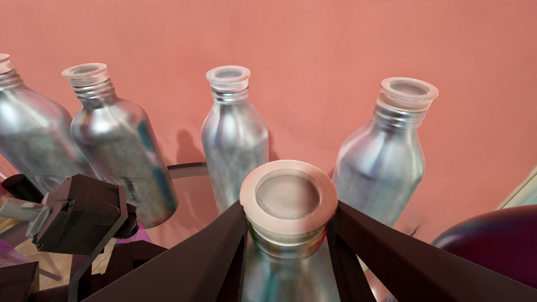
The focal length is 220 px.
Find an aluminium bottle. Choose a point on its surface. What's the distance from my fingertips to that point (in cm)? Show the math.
Where the fingertips would meet: pixel (286, 210), depth ≈ 9.4 cm
Aluminium bottle: pixel (112, 151), depth ≈ 22.8 cm
Forward = object depth − fingertip depth = 22.8 − 9.4 = 13.4 cm
Right of the fingertips ≈ -16.6 cm
Down from the fingertips ≈ -2.5 cm
Total distance = √(forward² + right² + down²) = √(13.4² + (-16.6)² + (-2.5)²) = 21.5 cm
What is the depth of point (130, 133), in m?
0.231
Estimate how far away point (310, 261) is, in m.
0.089
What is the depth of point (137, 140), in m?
0.240
